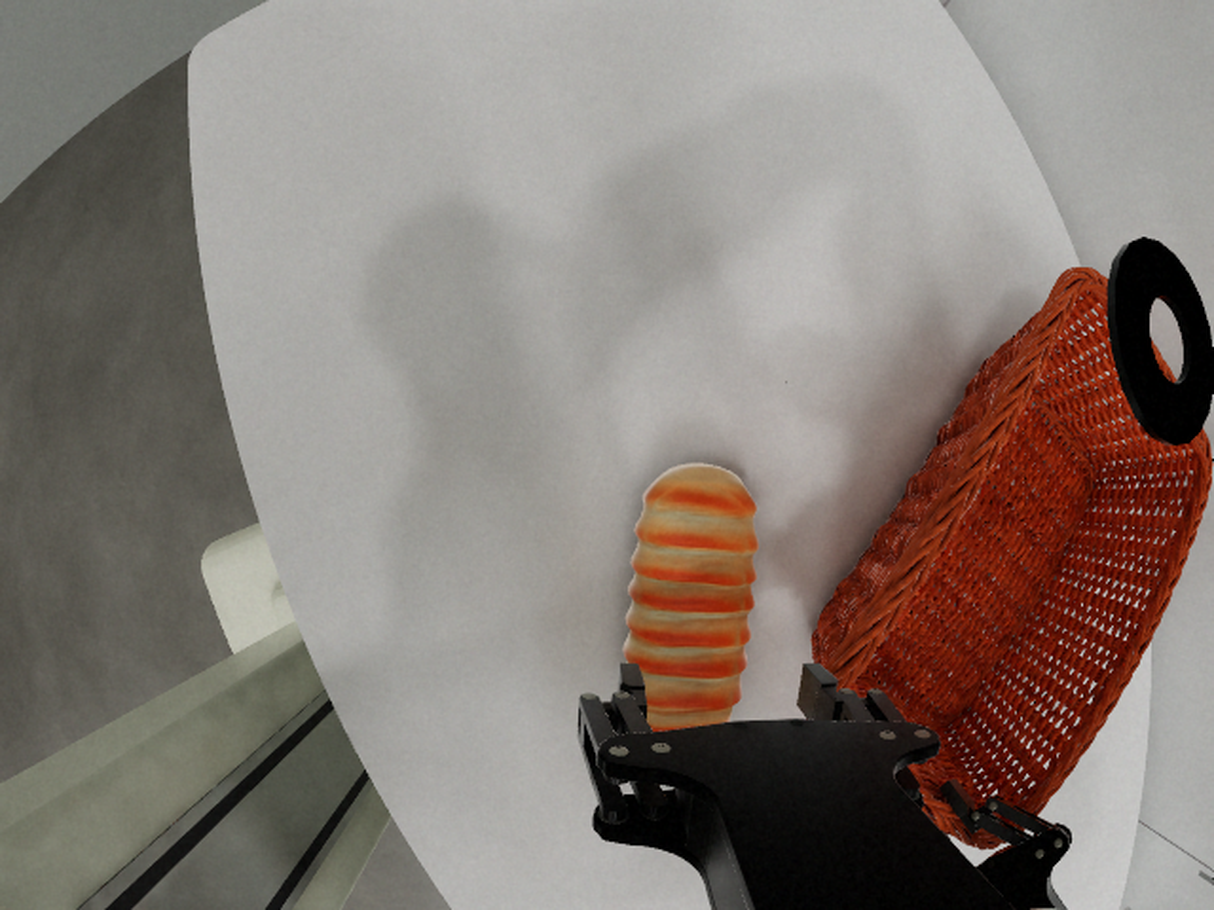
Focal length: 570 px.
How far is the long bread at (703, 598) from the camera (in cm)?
28.5
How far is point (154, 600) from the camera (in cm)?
101.1
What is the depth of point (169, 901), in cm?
17.6
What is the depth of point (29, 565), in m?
0.993
